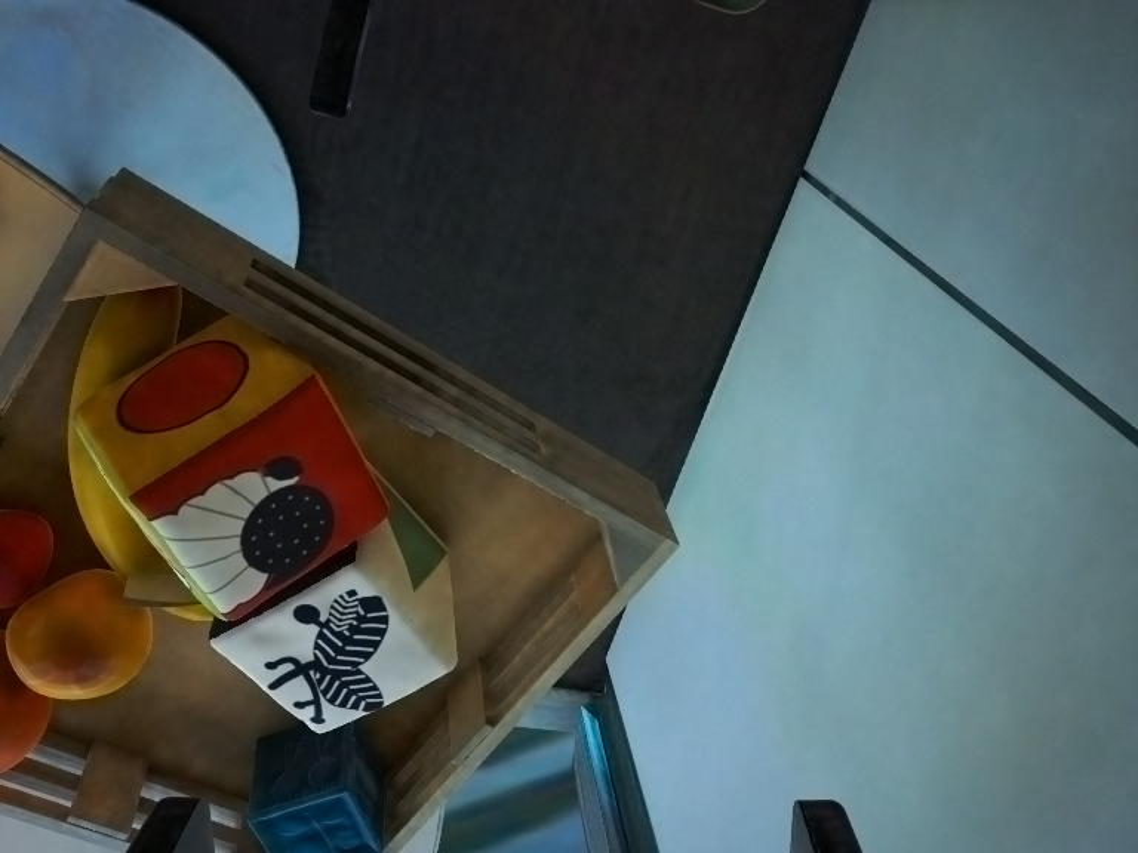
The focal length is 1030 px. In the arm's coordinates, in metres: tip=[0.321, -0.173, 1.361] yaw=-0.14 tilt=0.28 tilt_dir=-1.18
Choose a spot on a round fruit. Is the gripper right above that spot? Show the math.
Round fruit: pixel (101, 655)
Going straight down, the gripper lands: above the picture
Gap right in the picture ≈ -0.160 m
Gap up in the picture ≈ -0.175 m
Picture right, in the arm's axes = (cos(yaw), sin(yaw)) = (cos(-0.14), sin(-0.14)) = (0.990, -0.140)
Picture up, in the arm's axes = (-sin(yaw), cos(yaw)) = (0.140, 0.990)
Move = gap right × picture right + gap up × picture up = -0.160 × (0.990, -0.140) + (-0.175) × (0.140, 0.990) = (-0.183, -0.151) m
Target = tip + move = (0.321, -0.173) + (-0.183, -0.151) = (0.138, -0.324) m
Distance to move = √((-0.183)² + (-0.151)²) = 0.237 m
Lined up (within 0.02 m)? 0.237 ≥ 0.02, so no
